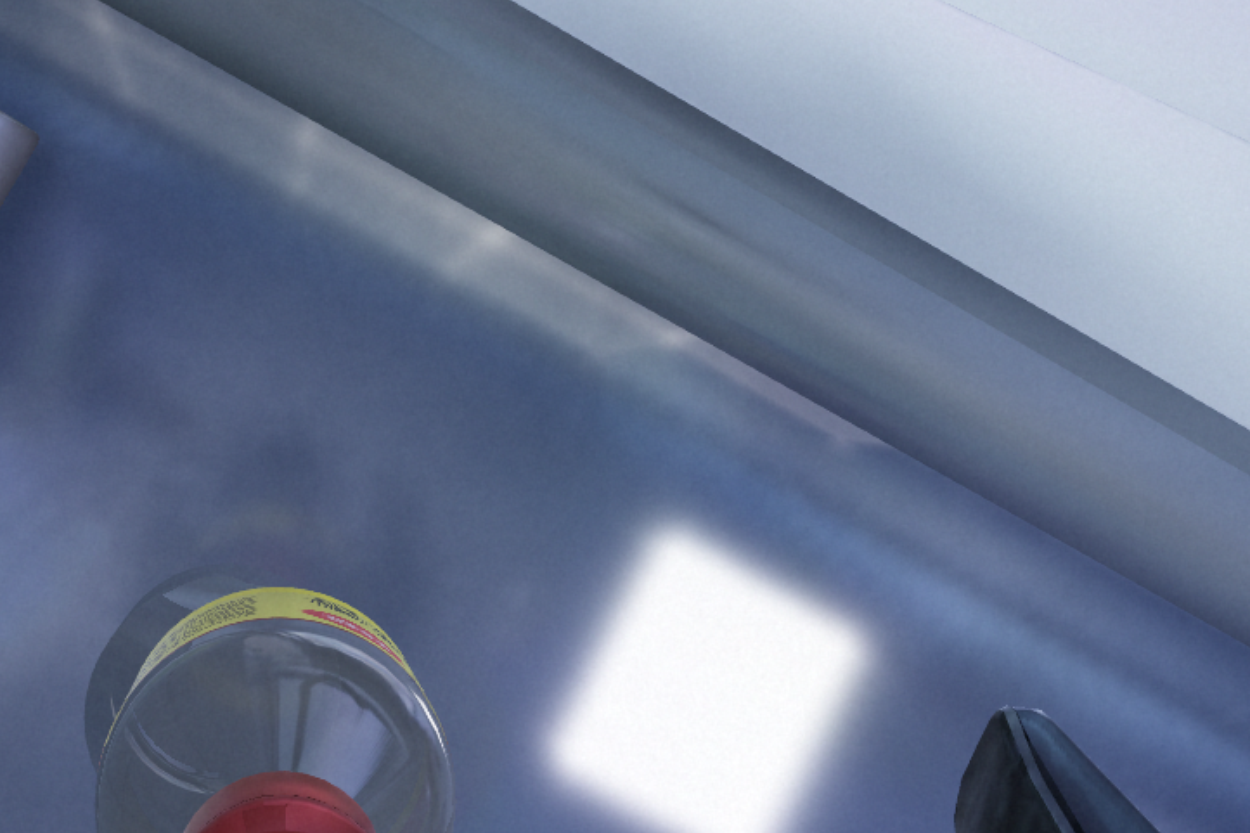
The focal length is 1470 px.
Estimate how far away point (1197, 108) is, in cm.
22.1
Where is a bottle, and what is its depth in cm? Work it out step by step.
Location: (217, 688)
Edge pixels: (97, 773), (455, 773)
Span in pixels = 455 - 97 = 358 px
Actual span ~ 5.6 cm
Distance = focal length * actual span / span in pixels = 1470 * 5.6 / 358 = 23.0 cm
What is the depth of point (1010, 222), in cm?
21.9
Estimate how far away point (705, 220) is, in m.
0.281
